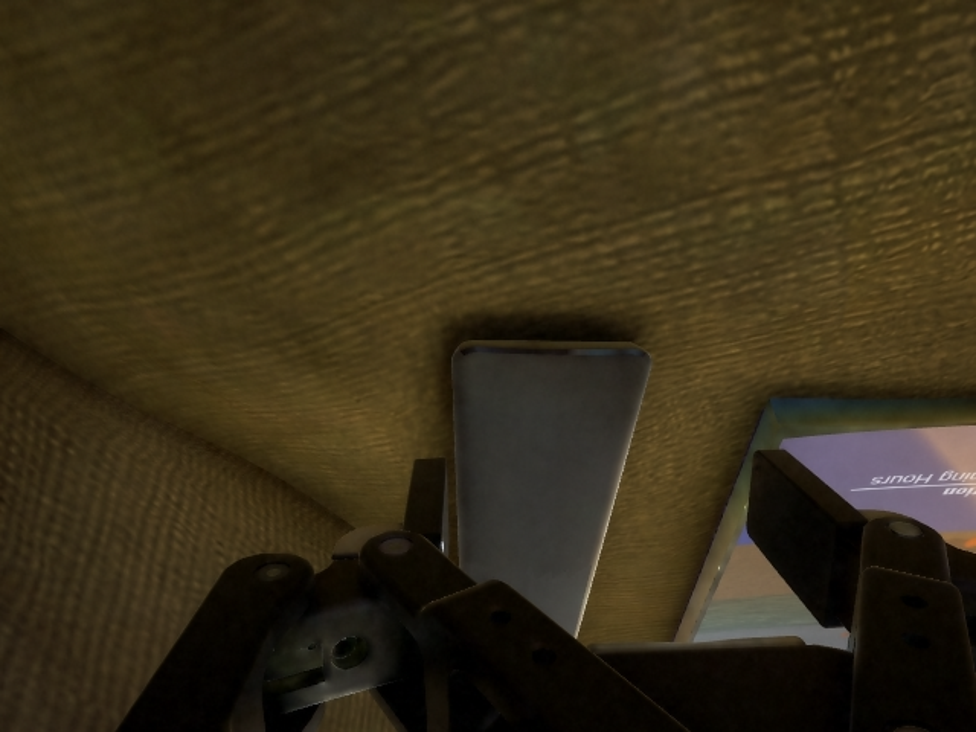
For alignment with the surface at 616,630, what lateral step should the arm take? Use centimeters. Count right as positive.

3.4

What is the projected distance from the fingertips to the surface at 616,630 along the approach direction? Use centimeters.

10.5

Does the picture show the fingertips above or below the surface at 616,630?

Above

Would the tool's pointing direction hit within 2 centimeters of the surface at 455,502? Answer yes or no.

No

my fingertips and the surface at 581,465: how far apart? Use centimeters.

1.1

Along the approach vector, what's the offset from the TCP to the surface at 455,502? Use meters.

0.048

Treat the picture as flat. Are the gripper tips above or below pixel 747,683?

Above

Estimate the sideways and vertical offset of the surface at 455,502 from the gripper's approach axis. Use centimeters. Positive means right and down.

-3.4, 2.9

